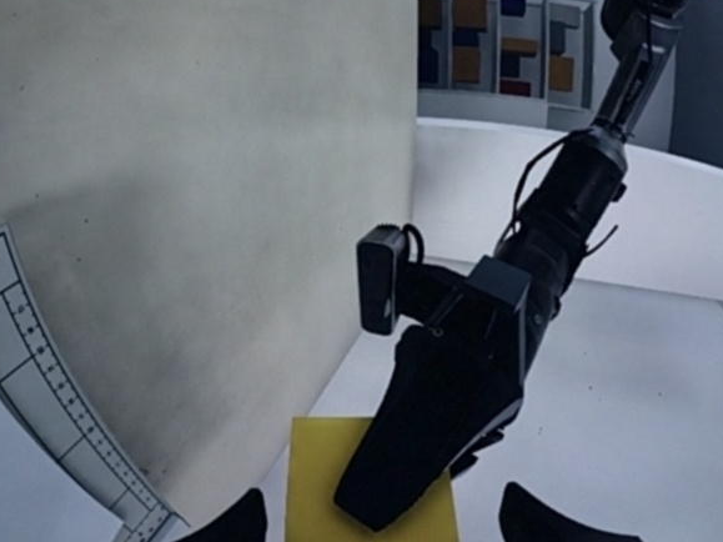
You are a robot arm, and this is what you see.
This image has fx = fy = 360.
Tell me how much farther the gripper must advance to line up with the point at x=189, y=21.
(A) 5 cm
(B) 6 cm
B

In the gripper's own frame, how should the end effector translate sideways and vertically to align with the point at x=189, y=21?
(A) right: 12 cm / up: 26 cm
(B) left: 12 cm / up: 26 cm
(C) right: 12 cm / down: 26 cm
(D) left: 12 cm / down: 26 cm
B

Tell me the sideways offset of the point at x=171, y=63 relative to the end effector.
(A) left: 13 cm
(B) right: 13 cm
A

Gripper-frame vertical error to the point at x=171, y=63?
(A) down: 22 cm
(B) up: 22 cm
B

